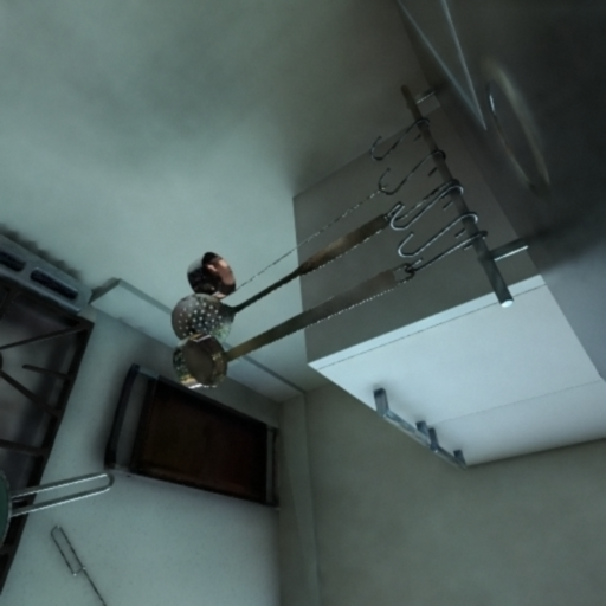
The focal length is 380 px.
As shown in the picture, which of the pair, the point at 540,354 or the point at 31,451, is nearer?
the point at 540,354

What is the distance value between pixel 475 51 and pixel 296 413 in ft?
3.725

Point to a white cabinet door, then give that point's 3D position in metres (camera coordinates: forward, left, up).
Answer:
[534, 419], at (0.662, -0.400, -0.201)

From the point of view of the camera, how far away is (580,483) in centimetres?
75.0

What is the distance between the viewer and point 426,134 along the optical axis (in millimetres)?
426

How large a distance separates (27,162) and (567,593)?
1162 mm

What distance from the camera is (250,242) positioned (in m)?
0.733

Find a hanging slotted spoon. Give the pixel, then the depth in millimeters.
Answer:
(369,231), 405 millimeters

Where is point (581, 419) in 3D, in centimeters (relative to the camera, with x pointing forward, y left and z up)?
(67.4, -49.0, -20.5)

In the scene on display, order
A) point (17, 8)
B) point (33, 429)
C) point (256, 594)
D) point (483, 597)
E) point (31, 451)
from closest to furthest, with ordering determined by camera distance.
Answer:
point (17, 8) < point (31, 451) < point (33, 429) < point (483, 597) < point (256, 594)

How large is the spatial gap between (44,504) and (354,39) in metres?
0.712

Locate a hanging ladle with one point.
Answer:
(191, 360)

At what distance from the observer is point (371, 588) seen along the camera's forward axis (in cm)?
86.6

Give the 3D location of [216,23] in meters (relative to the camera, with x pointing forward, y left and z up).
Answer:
(0.459, 0.104, 0.335)

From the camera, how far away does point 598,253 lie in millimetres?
130

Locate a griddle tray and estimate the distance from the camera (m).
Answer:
(200, 440), 0.905 m

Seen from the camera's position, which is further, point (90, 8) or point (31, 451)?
point (31, 451)

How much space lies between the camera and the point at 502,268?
0.383m

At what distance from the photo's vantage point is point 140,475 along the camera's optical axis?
0.736 m

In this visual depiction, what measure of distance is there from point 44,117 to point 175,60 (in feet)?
0.690

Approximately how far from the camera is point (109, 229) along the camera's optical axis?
2.271ft
